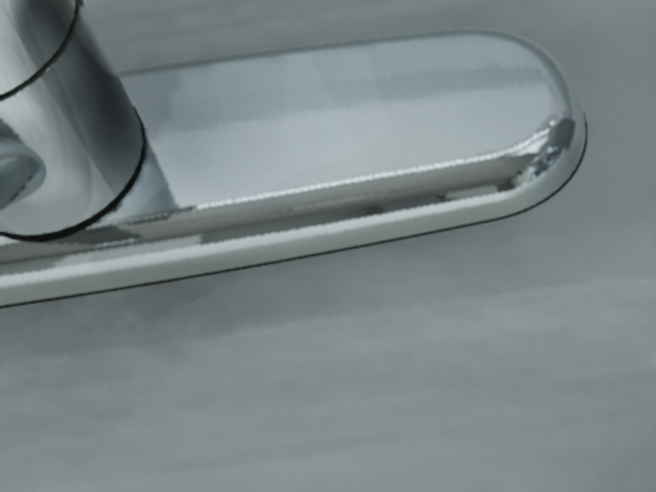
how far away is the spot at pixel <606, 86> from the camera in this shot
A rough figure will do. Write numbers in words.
twenty-three centimetres
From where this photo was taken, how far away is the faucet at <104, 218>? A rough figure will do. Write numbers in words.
twenty-one centimetres
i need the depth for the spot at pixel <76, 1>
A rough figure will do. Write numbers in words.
eighteen centimetres
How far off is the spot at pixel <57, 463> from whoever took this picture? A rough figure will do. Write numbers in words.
twenty-one centimetres
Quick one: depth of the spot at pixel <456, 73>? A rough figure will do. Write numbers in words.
twenty-two centimetres
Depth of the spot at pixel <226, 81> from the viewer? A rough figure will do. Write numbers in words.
twenty-two centimetres
